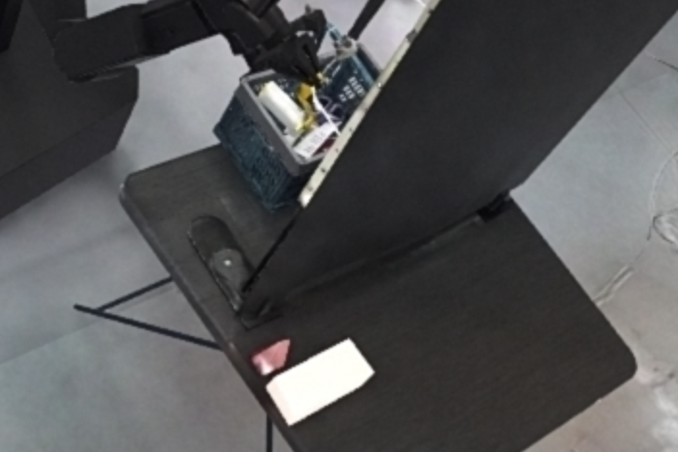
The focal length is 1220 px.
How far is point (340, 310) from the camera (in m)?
2.13
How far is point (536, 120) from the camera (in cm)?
208.1
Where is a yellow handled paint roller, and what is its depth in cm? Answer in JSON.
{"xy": [281, 109], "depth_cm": 200.6}
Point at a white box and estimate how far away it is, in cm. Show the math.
Pixel: (340, 369)
Opposite edges: (308, 359), (332, 401)
Span in pixels = √((332 - 308)² + (401 - 359)²) = 48 px
Real span ≈ 7.8 cm
Depth = focal length × real span / span in pixels = 1220 × 7.8 / 48 = 198.2 cm
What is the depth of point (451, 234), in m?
2.34
